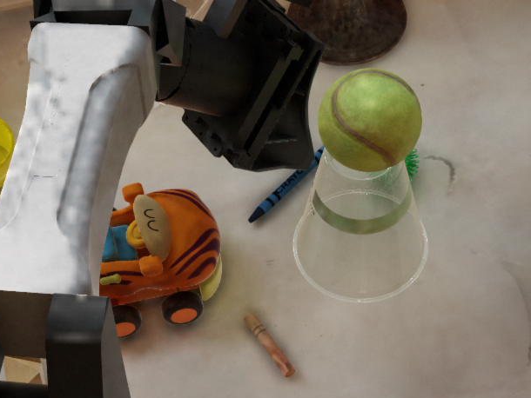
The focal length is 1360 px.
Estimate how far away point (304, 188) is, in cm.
99.3
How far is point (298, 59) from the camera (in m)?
0.87
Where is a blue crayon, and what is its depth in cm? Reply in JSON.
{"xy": [270, 200], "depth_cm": 98.0}
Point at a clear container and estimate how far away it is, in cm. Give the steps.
Location: (369, 260)
Opposite edges: (300, 219), (427, 238)
Span in the image = sqrt((427 - 300)^2 + (238 - 219)^2) = 128 px
Physical span: about 9.2 cm
Depth = focal length * physical span / span in the image = 1360 * 9.2 / 128 = 97.7 cm
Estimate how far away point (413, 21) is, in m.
1.07
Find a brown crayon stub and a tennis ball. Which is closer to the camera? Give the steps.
Brown crayon stub: at (284, 363), depth: about 90.8 cm
Tennis ball: at (386, 115), depth: about 81.4 cm
Compare the depths: 81.4 < 90.8
Closer: tennis ball
